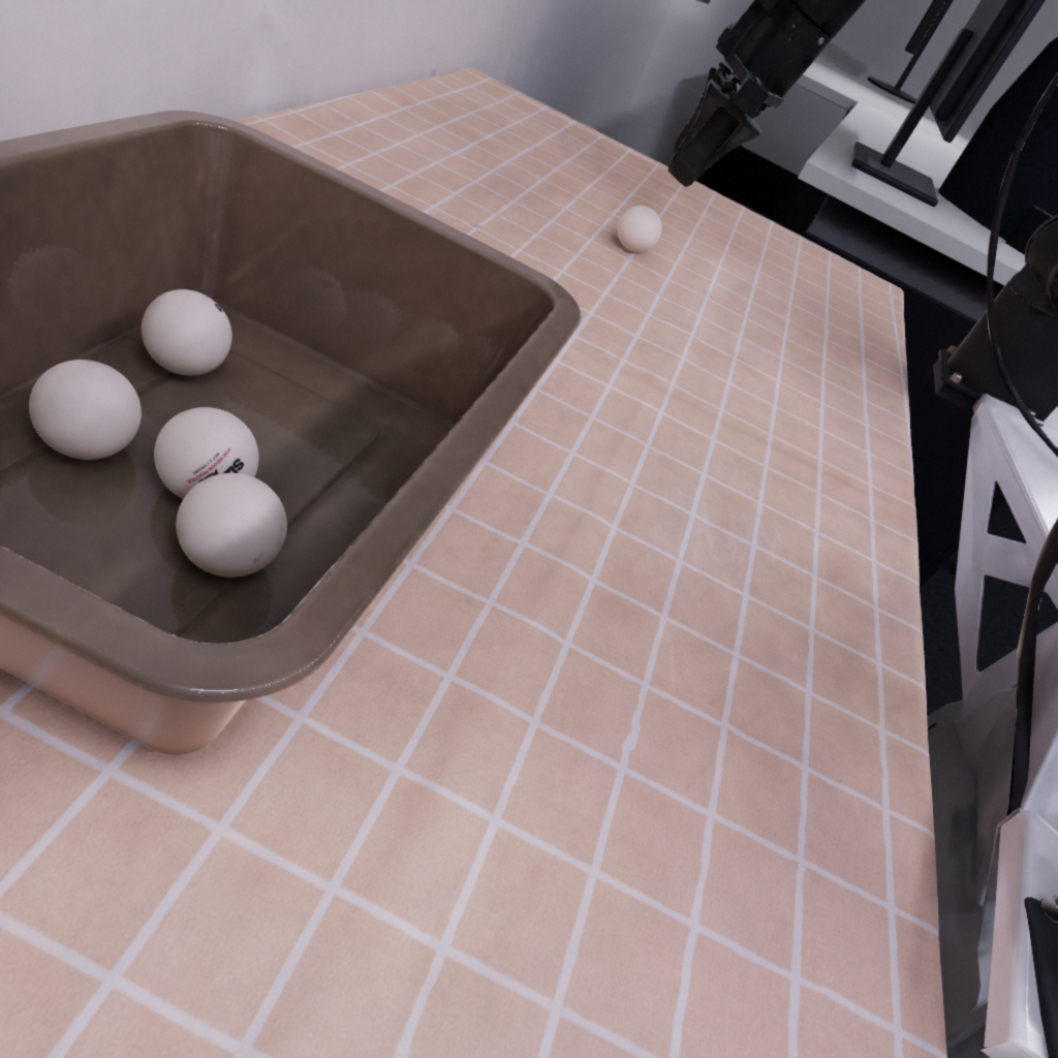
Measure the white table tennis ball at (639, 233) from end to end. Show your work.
Real size ≈ 3.9 cm
Endpoints: (639, 205), (639, 251)
Size in pixels = 251 - 205 = 46 px
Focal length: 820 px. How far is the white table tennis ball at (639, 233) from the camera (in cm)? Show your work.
Depth = focal length × real size / size in pixels = 820 × 3.9 / 46 = 69.5 cm
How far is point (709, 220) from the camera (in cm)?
92.2
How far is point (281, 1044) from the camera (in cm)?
22.0
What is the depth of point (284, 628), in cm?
20.6
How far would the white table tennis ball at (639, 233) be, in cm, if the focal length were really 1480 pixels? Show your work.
Depth = focal length × real size / size in pixels = 1480 × 3.9 / 46 = 125.5 cm
